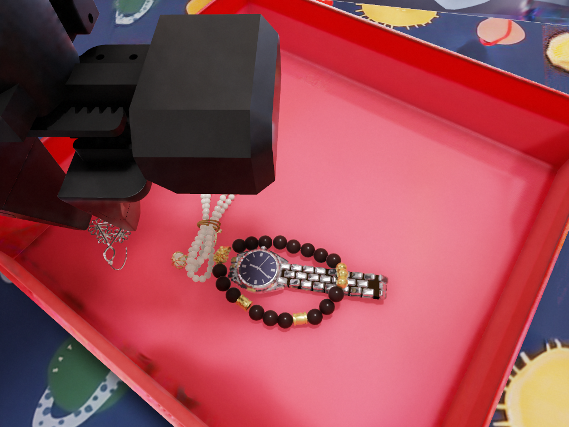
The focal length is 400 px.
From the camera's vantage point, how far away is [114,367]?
15.2 cm

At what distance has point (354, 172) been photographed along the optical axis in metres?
0.250

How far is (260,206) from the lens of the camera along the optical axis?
0.241 metres

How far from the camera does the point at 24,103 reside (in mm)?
111

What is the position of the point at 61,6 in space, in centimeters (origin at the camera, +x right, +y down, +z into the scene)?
(-7.1, -6.6, 12.7)

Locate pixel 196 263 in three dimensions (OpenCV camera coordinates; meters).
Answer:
(-0.048, 0.027, 0.216)

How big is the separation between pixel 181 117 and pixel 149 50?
0.030 metres

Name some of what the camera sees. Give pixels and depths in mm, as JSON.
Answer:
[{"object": "silver filigree earring", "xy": [98, 227], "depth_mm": 206}, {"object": "dark bead bracelet", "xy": [308, 248], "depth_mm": 216}, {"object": "silver wristwatch", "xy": [244, 272], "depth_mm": 211}, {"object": "white pearl necklace", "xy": [179, 259], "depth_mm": 216}]

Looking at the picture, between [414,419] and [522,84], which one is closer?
[414,419]

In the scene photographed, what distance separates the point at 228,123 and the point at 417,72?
185 millimetres

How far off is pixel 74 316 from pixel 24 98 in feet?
0.404

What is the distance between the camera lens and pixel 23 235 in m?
0.228

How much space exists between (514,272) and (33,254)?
10.52 inches

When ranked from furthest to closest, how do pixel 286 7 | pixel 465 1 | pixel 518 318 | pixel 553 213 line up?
pixel 465 1 → pixel 286 7 → pixel 553 213 → pixel 518 318

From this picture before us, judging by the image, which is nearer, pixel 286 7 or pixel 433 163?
pixel 433 163

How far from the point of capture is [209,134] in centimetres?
10.9

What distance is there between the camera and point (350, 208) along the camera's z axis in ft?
0.778

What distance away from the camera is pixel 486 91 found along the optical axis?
0.764 feet
